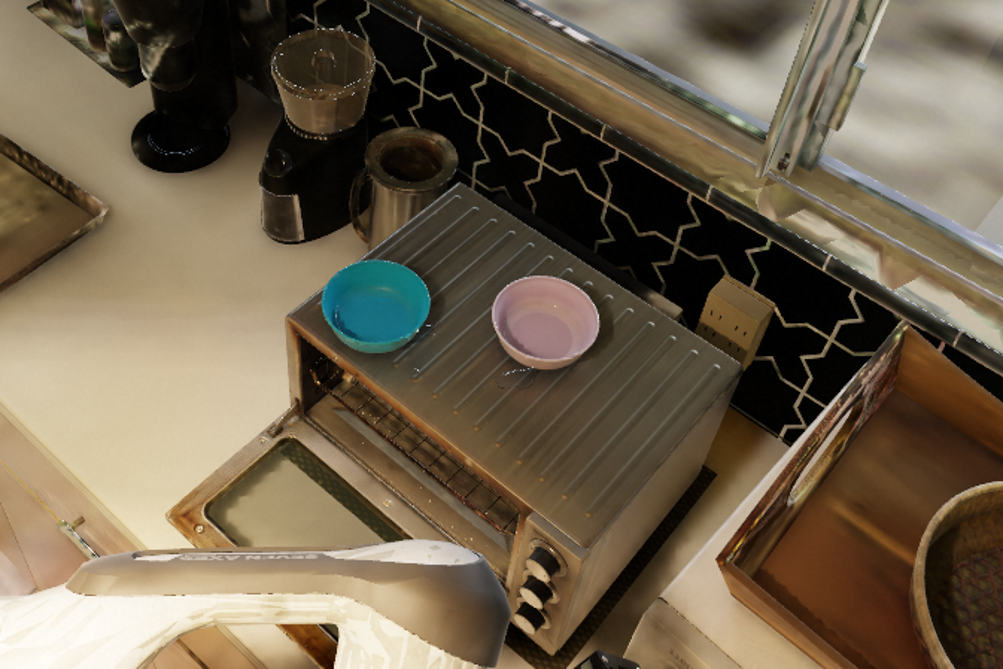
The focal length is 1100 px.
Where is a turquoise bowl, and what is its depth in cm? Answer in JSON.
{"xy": [371, 303], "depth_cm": 122.6}
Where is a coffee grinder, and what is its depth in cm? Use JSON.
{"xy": [342, 61], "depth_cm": 152.2}
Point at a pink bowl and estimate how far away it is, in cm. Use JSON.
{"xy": [568, 327], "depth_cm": 122.2}
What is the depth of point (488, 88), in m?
1.47
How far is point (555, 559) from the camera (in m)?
1.06
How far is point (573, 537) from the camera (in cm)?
105.0
